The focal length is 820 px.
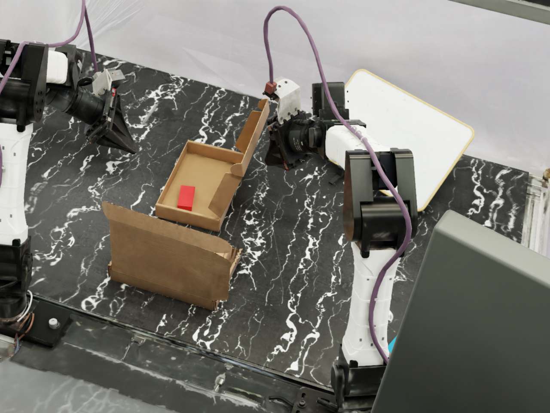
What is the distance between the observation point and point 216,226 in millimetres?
1593

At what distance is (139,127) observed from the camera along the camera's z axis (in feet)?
5.910

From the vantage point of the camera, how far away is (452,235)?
625 mm

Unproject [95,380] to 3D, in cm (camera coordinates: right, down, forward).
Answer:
(-29.4, 28.5, 134.2)

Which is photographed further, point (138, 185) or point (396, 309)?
point (138, 185)

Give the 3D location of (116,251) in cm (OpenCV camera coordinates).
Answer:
(-27.6, 7.9, 142.8)

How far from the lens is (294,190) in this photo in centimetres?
170.9

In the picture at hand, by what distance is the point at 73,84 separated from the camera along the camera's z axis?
5.012 ft

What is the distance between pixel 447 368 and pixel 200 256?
2.329 feet

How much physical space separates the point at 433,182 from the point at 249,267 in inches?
16.72

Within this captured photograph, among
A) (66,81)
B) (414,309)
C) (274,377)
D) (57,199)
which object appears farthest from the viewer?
(57,199)

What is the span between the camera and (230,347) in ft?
4.645

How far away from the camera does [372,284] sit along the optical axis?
1.156m

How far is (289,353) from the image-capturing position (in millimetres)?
1420

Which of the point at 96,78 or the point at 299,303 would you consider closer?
the point at 299,303

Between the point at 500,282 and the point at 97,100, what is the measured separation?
1.138 metres

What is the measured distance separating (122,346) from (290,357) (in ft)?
0.945
